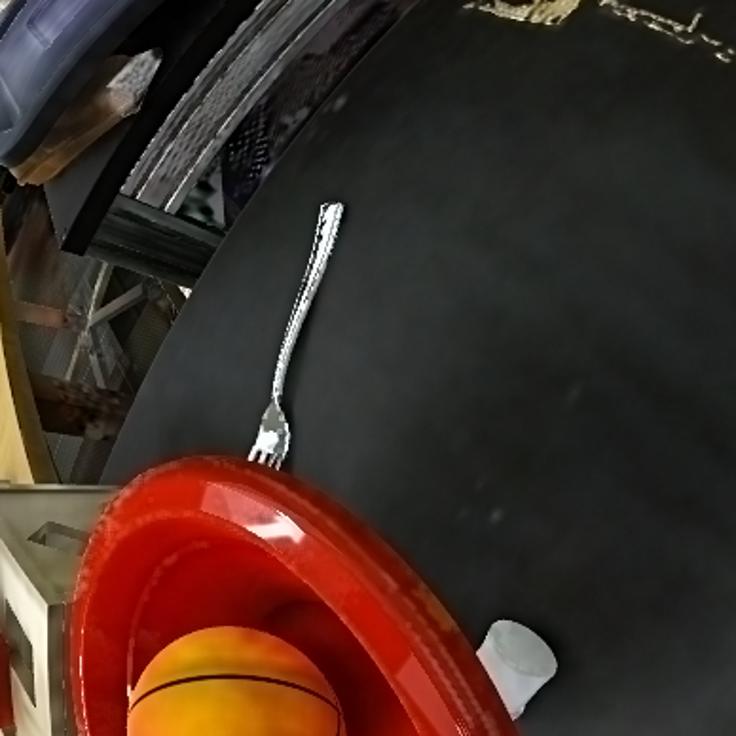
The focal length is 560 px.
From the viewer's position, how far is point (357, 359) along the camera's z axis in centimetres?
28.8

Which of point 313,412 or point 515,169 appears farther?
point 313,412

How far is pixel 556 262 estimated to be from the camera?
0.237 meters

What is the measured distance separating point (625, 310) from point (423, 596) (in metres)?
0.170

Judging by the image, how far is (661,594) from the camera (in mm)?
182

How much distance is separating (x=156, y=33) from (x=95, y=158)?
0.314 feet

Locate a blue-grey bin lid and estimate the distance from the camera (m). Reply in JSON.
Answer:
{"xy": [61, 36], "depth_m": 0.300}

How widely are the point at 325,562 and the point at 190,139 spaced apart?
34.8 cm

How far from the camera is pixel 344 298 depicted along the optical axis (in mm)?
302

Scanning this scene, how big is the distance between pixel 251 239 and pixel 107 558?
25.0cm

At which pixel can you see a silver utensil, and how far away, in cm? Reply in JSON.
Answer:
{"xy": [325, 236], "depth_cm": 31.7}

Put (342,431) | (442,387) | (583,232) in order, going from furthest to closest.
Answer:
(342,431) > (442,387) > (583,232)

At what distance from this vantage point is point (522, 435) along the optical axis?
0.229 m

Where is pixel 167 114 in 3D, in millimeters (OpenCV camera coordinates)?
(-138, -169, 339)

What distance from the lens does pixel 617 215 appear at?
0.740 feet

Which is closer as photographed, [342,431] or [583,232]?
[583,232]

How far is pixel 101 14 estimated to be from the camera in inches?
11.23

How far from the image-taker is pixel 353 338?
0.292 meters

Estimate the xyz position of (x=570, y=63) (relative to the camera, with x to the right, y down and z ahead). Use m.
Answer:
(0.093, -0.166, 0.257)
